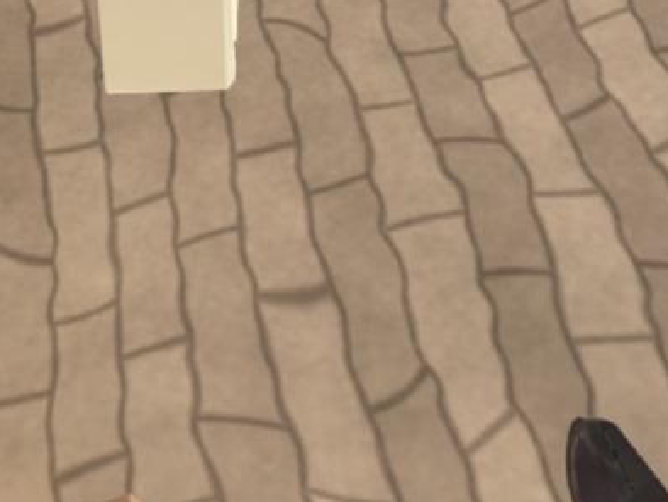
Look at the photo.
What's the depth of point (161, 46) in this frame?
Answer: 19.4 centimetres
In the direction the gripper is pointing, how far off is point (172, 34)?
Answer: 8.9 centimetres
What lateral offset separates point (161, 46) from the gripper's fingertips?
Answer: left by 0.5 centimetres
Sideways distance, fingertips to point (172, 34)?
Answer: left by 0.3 centimetres
